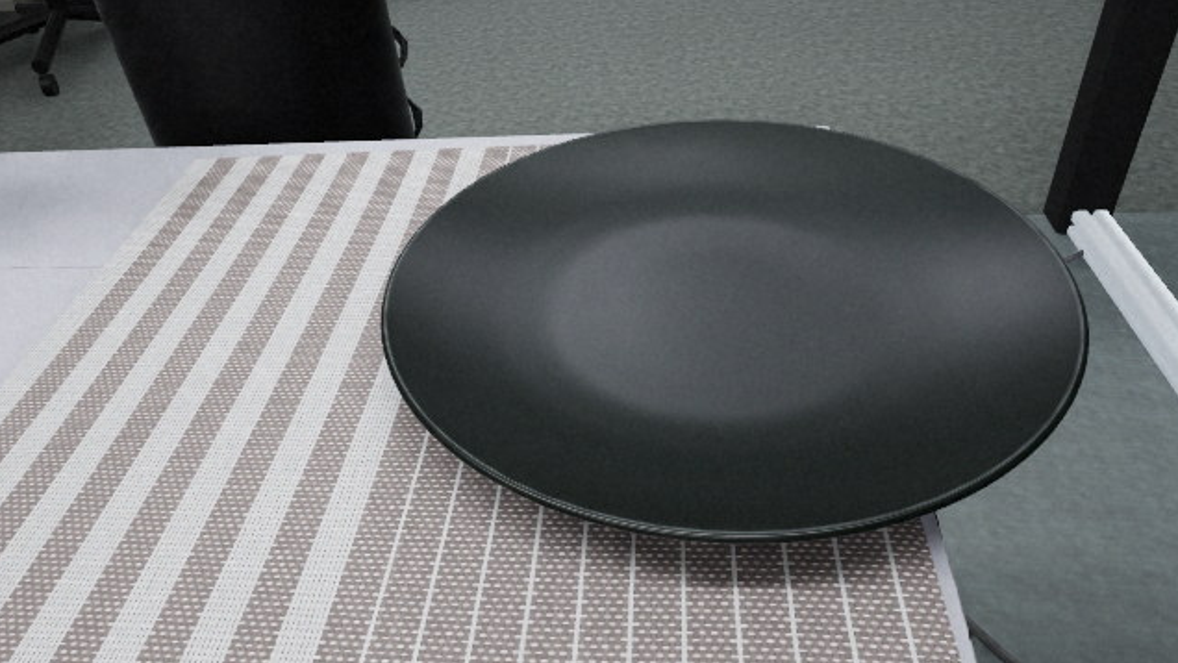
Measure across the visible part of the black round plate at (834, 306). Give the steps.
Physical size ≈ 19.9 cm
Opposite edges: (382, 331), (1089, 331)
Size in pixels = 1089 - 382 = 707 px
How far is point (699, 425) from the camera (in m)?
0.239
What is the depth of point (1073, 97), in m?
1.651
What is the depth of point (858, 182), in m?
0.317
